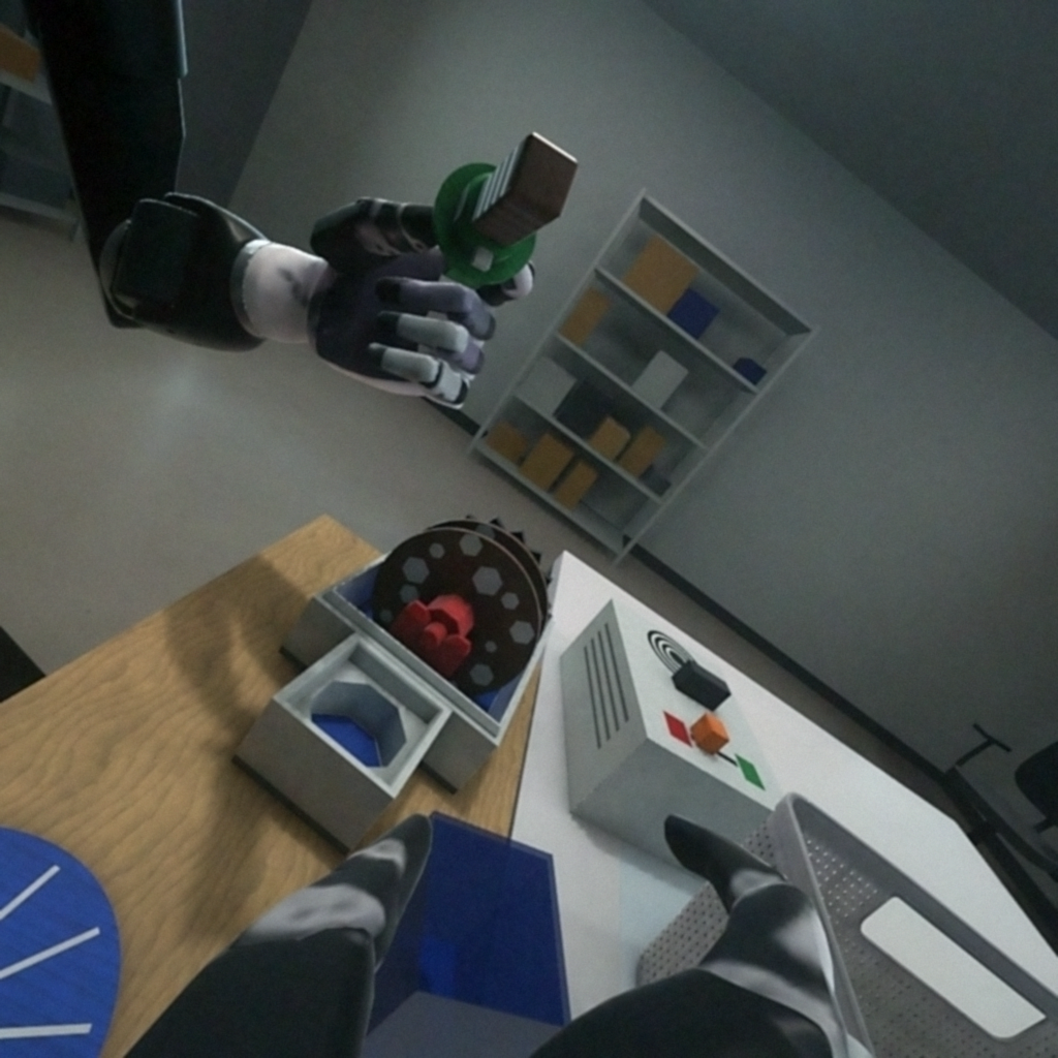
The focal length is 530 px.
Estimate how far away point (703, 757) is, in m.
0.35
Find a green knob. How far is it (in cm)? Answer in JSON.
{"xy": [456, 192], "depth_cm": 20.6}
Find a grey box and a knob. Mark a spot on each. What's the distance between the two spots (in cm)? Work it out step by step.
Grey box: at (355, 716), depth: about 30.0 cm
Knob: at (458, 621), depth: about 30.7 cm
Offset across the image: about 7.7 cm
Depth offset = 30.7 - 30.0 = 0.7 cm
Straight-line distance = sqrt(offset across the image^2 + depth offset^2) = sqrt(7.7^2 + 0.7^2) = 7.7 cm
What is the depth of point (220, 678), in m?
0.28
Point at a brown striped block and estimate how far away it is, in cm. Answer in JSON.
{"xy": [508, 195], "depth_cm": 16.0}
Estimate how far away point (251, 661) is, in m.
0.30
